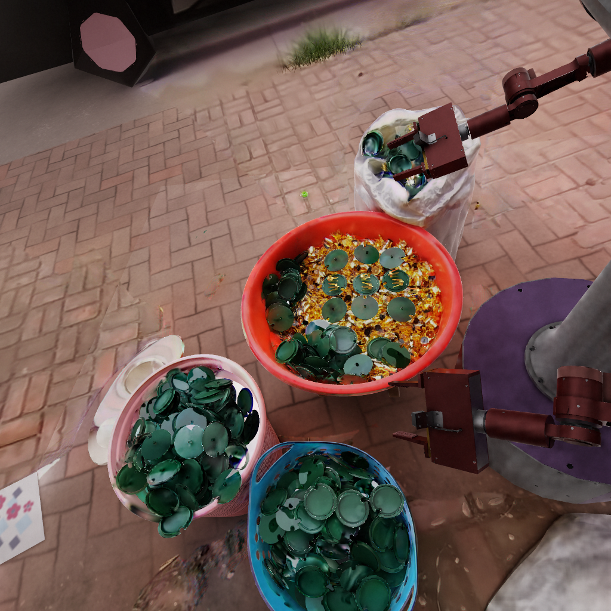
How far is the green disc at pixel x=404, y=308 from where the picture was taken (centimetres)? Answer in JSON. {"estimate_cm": 106.6}
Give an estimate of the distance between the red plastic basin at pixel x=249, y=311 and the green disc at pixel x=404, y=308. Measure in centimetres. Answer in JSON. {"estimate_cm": 43.5}
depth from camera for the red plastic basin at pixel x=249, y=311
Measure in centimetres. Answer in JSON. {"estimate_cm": 109.5}
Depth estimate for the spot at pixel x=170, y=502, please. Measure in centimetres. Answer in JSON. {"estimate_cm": 87.4}
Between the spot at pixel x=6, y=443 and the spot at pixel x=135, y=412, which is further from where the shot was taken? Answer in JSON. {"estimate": "spot at pixel x=6, y=443"}
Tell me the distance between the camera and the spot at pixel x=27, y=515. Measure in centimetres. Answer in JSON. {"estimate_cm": 134.3}
